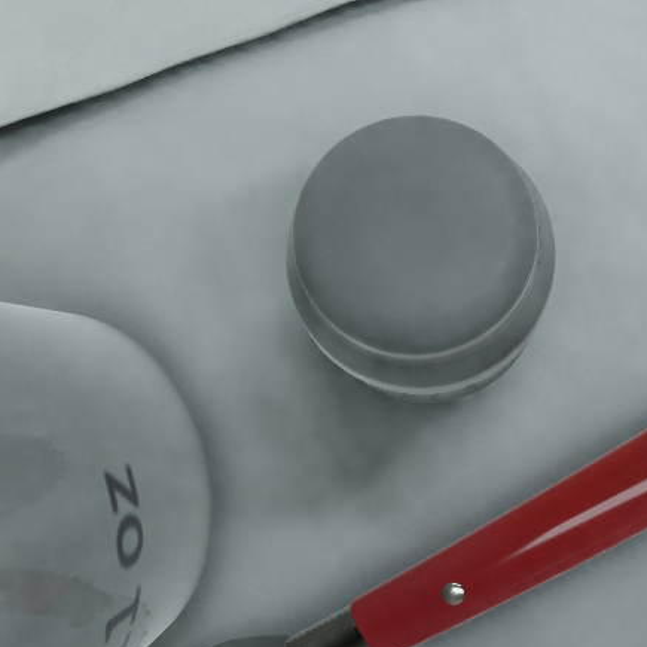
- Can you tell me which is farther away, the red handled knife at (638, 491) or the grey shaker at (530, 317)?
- the red handled knife
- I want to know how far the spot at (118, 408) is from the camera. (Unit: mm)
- approximately 124 mm
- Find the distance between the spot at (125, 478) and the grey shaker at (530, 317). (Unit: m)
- approximately 0.07 m
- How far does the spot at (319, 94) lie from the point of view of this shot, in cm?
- approximately 16 cm
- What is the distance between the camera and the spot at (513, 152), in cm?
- approximately 15 cm
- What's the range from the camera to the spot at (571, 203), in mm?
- approximately 150 mm
